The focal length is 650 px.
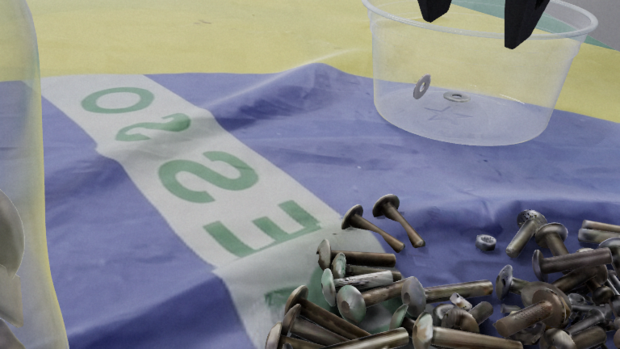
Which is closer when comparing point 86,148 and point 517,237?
point 517,237

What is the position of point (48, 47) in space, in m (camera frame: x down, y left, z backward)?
(-0.089, 0.182, -0.453)

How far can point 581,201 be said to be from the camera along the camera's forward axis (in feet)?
0.916

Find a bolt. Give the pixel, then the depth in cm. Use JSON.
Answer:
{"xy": [524, 220], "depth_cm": 25.7}

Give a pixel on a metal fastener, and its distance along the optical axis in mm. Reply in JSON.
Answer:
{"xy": [412, 291], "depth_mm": 207}

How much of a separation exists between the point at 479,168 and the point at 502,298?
0.109 m

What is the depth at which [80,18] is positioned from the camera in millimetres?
527

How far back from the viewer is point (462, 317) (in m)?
0.195

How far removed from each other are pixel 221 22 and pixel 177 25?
3.8cm

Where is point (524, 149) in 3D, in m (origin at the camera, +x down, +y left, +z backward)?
(-0.013, -0.112, -0.339)

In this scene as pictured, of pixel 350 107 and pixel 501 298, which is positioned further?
pixel 350 107

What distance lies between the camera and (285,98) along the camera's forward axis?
0.382 metres

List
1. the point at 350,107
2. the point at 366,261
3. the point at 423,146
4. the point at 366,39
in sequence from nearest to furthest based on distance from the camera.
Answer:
the point at 366,261 → the point at 423,146 → the point at 350,107 → the point at 366,39

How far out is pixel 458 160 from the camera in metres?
0.322

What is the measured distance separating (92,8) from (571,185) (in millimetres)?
429

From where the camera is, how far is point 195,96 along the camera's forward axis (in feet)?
1.253

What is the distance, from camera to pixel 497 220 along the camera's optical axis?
0.263 meters

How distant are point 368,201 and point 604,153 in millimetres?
144

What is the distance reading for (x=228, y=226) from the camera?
0.255 metres
